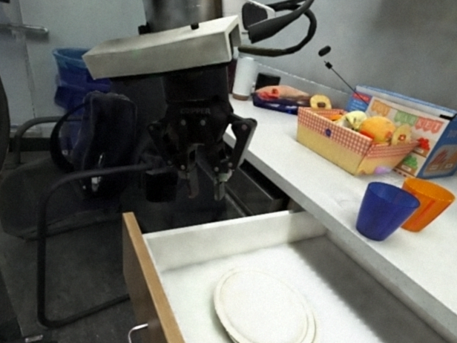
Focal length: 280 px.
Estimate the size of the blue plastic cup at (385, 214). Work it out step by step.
True size ≈ 10.0 cm
Endpoints: (375, 241), (397, 187)
Size in pixels = √((397 − 375)² + (241 − 187)²) = 58 px
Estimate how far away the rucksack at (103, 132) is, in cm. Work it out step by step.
True size ≈ 30.8 cm
Endpoints: (51, 132), (135, 132)
Size in pixels = 135 − 51 = 84 px
Distance from the camera = focal length × true size ÷ size in pixels = 280 × 30.8 ÷ 84 = 102.7 cm
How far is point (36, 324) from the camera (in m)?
1.15
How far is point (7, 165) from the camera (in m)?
1.23
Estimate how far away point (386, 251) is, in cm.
45.2
